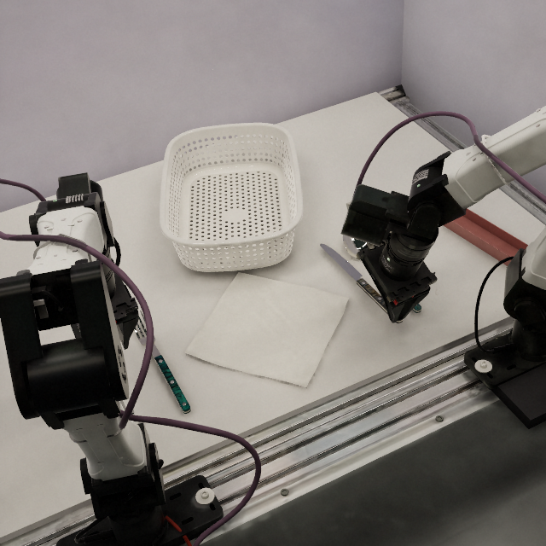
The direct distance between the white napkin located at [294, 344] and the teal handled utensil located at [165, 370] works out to 20 cm.
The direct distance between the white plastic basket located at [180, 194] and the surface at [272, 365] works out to 46 cm.
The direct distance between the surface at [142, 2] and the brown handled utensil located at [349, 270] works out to 62 cm.
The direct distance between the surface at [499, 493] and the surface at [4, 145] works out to 105 cm.
